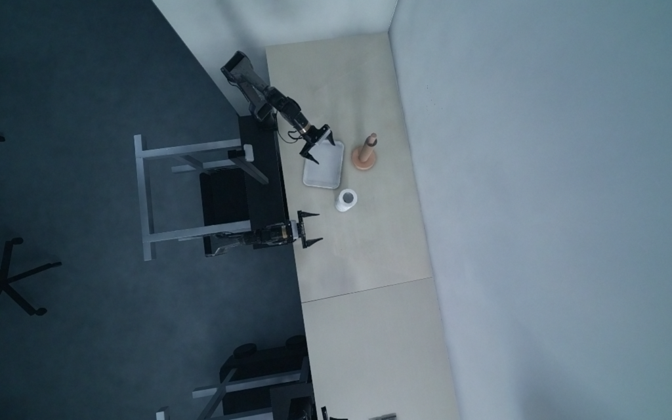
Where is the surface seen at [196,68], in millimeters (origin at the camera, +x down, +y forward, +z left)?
(-1231, 2126, 1214)

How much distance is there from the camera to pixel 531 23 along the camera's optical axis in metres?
0.545

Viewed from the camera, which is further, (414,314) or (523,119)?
(414,314)

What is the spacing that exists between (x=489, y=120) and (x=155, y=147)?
2.387 metres

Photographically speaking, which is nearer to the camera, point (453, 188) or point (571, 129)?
point (571, 129)

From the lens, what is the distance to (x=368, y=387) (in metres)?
1.228

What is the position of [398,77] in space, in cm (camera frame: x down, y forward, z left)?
(-73.6, 135.3, -34.3)

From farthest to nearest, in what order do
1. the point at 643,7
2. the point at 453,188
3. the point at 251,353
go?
the point at 251,353 > the point at 453,188 > the point at 643,7

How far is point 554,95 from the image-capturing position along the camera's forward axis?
51.9cm

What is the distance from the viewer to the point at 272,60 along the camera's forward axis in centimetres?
136.6

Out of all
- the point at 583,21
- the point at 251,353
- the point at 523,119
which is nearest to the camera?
the point at 583,21

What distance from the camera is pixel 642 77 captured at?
380 mm

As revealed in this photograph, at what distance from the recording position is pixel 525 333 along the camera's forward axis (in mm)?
700

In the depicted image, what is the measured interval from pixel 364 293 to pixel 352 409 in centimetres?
56.3

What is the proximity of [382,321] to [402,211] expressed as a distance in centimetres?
58.3

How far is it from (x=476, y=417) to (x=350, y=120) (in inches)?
59.94

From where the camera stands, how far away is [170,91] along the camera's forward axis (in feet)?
6.887

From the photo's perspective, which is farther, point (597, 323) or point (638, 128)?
point (597, 323)

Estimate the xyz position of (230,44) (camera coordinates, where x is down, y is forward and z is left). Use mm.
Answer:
(-899, 1325, 571)

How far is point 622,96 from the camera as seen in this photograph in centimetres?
40.7

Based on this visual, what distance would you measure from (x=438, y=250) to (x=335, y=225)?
526 mm

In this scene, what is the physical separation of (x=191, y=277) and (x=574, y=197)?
7.494ft

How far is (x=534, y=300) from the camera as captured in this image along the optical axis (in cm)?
65.2
